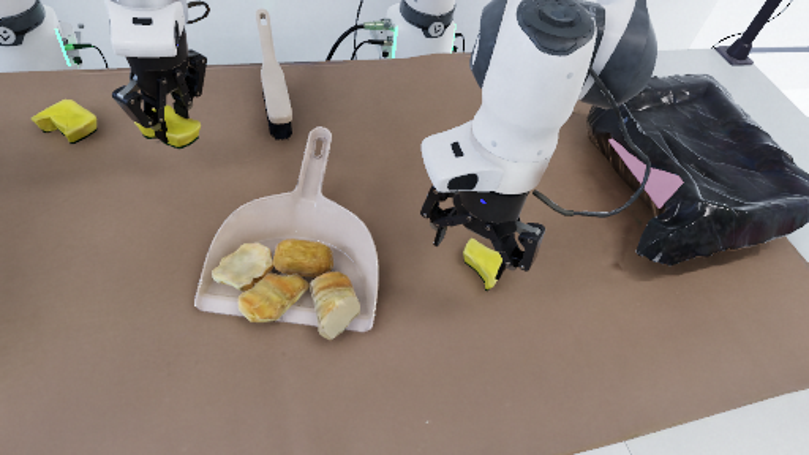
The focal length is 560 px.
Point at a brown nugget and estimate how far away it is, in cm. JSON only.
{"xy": [307, 259], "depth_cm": 73.6}
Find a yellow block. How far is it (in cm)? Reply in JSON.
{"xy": [177, 139], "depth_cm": 76.8}
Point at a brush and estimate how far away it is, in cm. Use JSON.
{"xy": [282, 127], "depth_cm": 91.4}
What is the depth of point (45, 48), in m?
1.045
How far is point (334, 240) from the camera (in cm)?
79.5
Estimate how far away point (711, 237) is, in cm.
81.1
